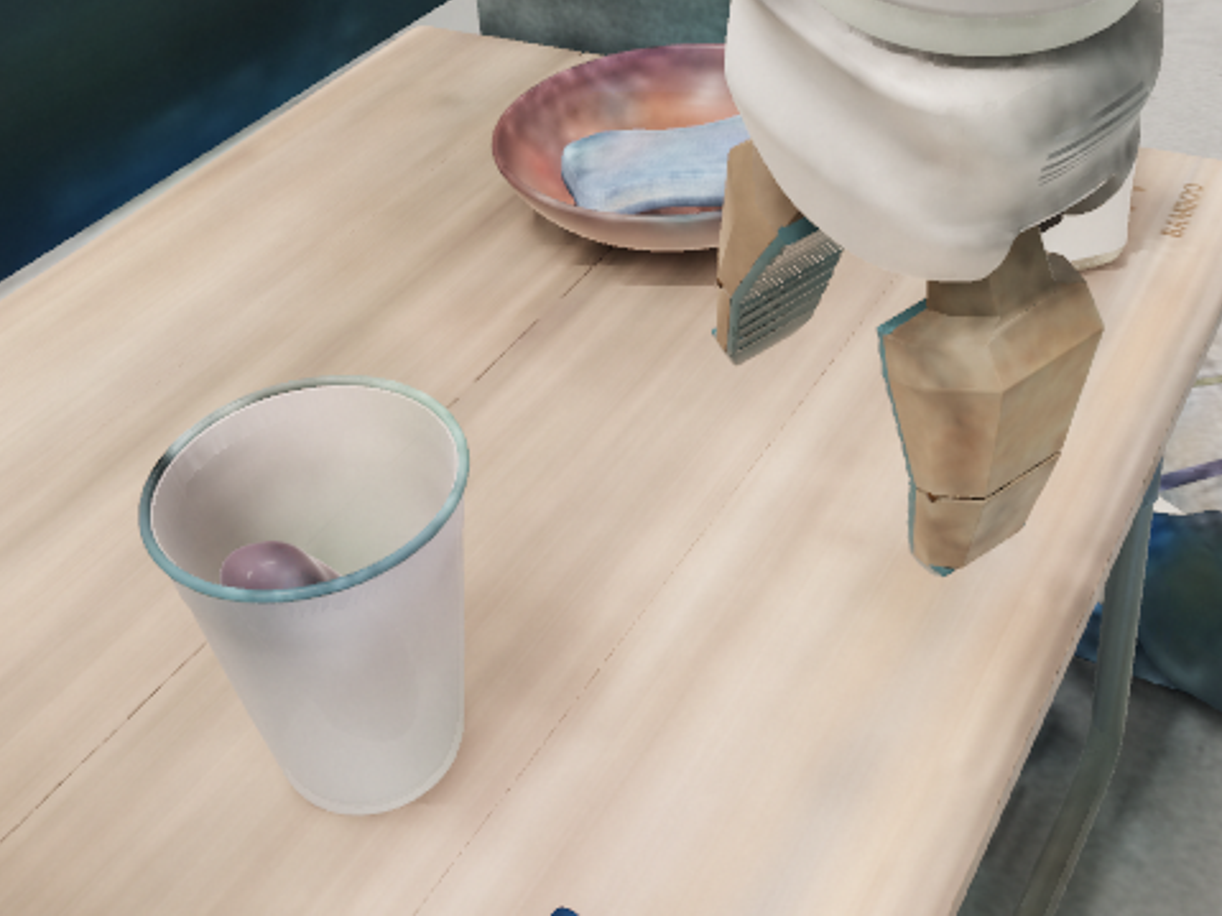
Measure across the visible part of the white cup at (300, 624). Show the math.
True span ~ 14.1 cm
Endpoints: (297, 790), (305, 378)
Apparent span = sqrt((305 - 297)**2 + (790 - 378)**2) = 412 px
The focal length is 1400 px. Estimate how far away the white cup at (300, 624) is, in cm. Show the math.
Depth = focal length * true span / apparent span = 1400 * 14.1 / 412 = 47.9 cm
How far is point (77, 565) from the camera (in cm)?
60.8
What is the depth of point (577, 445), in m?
0.635
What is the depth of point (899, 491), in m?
0.586
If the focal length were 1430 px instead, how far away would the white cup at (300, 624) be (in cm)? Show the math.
Depth = focal length * true span / apparent span = 1430 * 14.1 / 412 = 48.9 cm
